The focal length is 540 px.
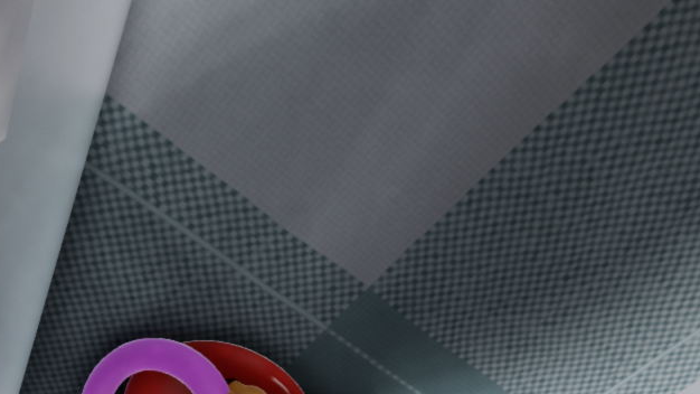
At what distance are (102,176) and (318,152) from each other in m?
0.040

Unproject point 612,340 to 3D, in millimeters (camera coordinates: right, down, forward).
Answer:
(56, 31, 124)

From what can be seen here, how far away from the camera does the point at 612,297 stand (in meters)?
0.119

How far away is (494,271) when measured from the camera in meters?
0.113

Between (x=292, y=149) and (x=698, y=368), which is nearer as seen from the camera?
(x=292, y=149)

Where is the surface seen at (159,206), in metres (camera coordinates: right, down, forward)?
(-0.036, 0.002, 0.099)

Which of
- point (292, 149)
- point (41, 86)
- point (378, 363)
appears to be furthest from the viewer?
point (378, 363)

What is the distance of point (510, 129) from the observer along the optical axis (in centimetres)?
10.2

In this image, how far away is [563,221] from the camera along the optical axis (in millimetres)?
110

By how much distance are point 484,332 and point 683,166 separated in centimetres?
4.8

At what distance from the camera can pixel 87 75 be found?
7.4 centimetres

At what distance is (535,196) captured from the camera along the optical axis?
0.107 metres

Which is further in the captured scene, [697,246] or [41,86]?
[697,246]

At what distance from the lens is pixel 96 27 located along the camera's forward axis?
7.0cm

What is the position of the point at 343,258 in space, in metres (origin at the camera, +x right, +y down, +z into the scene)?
(-0.002, 0.012, 0.108)

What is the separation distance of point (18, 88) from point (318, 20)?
0.168ft

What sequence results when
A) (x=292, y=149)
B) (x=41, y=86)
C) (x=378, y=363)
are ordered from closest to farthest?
(x=41, y=86) < (x=292, y=149) < (x=378, y=363)

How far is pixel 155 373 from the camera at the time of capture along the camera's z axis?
4.25 inches

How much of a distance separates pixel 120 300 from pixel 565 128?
0.300 feet

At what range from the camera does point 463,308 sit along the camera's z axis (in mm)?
116

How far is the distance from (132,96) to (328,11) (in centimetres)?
3.6

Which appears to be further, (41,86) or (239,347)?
(239,347)

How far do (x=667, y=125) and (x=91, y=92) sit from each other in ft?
0.321
